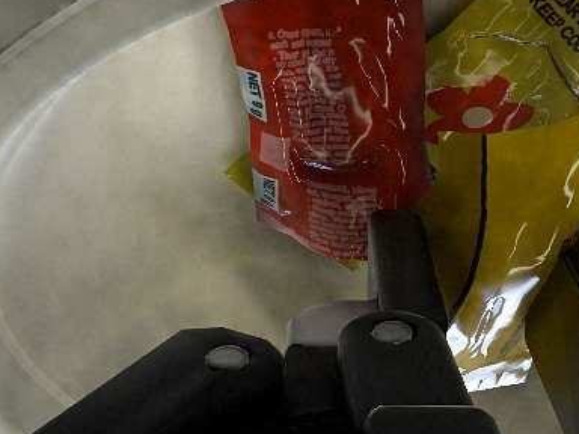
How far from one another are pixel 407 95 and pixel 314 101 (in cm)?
1.5

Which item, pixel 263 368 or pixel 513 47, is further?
pixel 513 47

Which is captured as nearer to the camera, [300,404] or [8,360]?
[300,404]

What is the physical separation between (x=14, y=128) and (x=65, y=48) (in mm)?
14

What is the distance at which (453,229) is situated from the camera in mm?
161

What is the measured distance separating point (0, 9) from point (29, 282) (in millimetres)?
46

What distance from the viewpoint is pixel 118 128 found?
20.4 centimetres

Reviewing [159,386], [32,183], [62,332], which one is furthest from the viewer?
[62,332]

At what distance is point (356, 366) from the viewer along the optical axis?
4.69 inches

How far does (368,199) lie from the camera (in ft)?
0.65

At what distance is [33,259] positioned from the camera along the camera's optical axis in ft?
0.61

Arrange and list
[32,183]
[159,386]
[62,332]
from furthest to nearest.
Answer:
[62,332] → [32,183] → [159,386]

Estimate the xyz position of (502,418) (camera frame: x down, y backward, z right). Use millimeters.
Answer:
(40, -226, 42)

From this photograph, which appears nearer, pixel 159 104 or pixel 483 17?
pixel 483 17

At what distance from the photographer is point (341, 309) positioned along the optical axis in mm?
143

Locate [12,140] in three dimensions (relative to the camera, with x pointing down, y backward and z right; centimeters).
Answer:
(-1.0, -14.8, -3.5)

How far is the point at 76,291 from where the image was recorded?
200 millimetres

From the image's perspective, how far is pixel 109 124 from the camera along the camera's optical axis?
202 mm

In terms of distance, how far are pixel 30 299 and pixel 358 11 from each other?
2.75 inches

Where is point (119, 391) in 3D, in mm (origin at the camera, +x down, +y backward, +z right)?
(17, -115, -17)

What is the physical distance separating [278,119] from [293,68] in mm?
11

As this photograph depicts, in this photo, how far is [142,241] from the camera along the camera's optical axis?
0.21 metres
